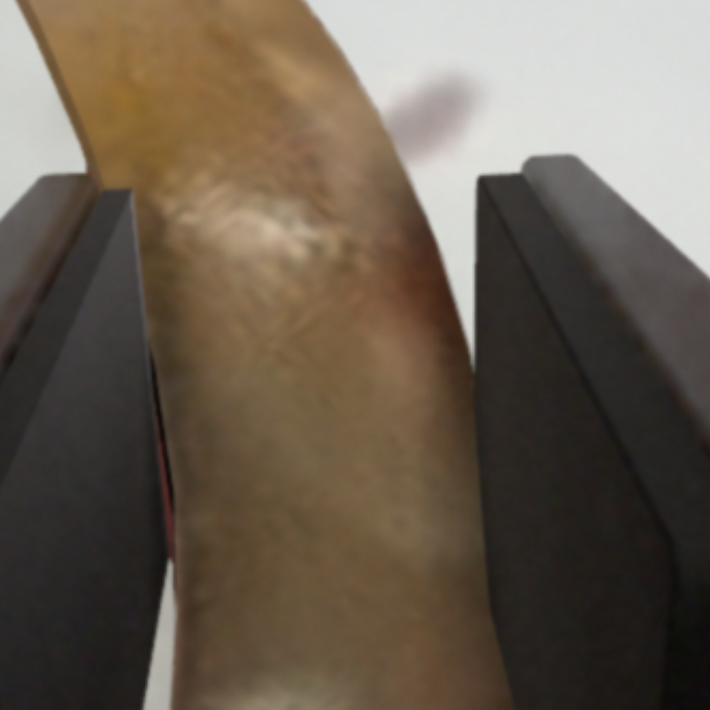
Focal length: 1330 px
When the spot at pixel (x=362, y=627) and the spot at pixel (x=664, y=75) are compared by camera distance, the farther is the spot at pixel (x=664, y=75).
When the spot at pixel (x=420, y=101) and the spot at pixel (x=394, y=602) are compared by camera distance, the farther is the spot at pixel (x=420, y=101).
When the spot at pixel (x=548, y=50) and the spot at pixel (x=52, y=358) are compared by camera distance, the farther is the spot at pixel (x=548, y=50).
